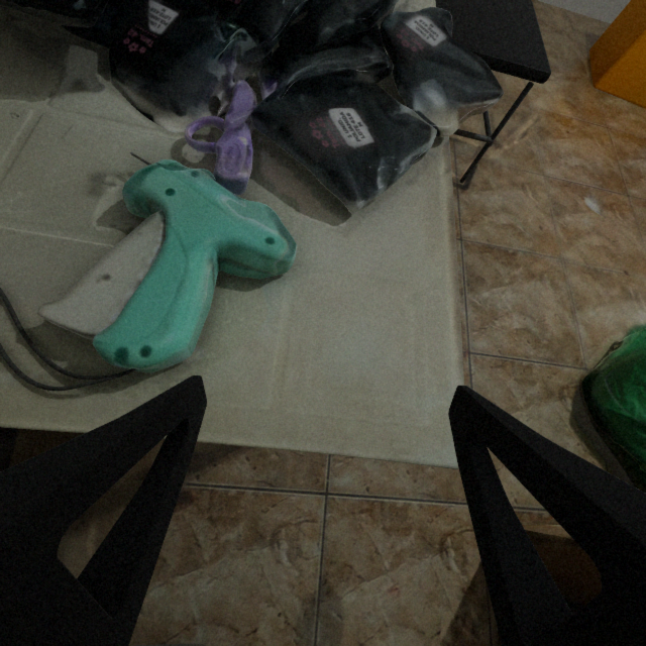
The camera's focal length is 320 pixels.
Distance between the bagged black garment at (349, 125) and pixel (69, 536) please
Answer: 40.5in
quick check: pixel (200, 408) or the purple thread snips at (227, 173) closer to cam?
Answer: Pixel (200, 408)
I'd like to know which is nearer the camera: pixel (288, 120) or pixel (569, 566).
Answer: Pixel (288, 120)
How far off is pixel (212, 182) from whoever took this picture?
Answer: 8.6in
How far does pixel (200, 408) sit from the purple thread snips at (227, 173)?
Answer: 7.0in
